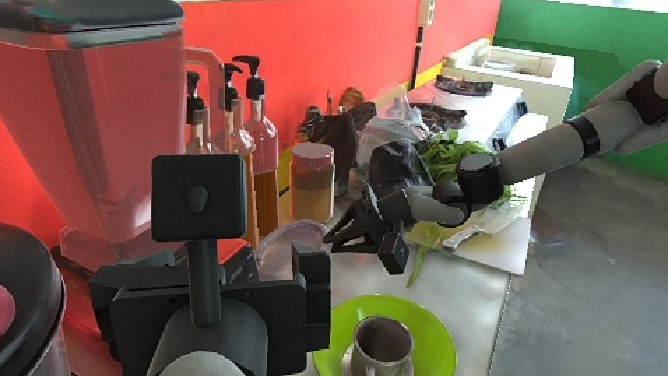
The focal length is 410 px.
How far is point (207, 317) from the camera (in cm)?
20.1
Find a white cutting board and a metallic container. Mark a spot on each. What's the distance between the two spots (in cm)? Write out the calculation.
White cutting board: pixel (496, 250), depth ≈ 78.2 cm
Metallic container: pixel (383, 368), depth ≈ 47.7 cm
Difference in the image plane ≈ 24.1 cm
Depth difference = 78.2 − 47.7 = 30.5 cm
Straight-line distance = √(difference in the image plane² + depth difference²) = √(24.1² + 30.5²) = 38.9 cm
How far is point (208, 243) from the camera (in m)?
0.197
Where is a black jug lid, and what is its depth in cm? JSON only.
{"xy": [111, 6], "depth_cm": 30.1}
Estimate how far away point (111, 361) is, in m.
0.367
